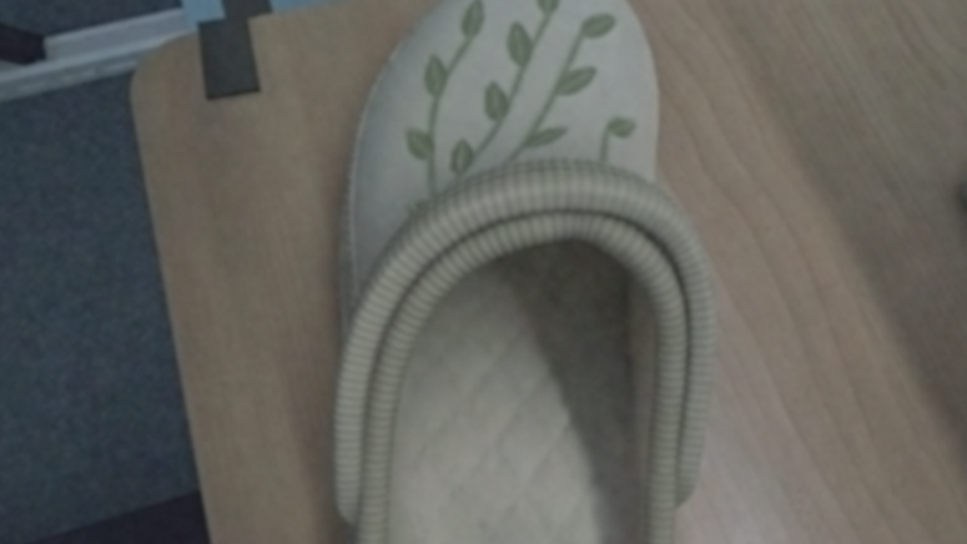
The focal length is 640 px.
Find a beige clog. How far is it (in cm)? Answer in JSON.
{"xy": [535, 114], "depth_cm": 17.7}
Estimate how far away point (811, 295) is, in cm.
23.5
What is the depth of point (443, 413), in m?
0.19
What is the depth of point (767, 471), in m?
0.22
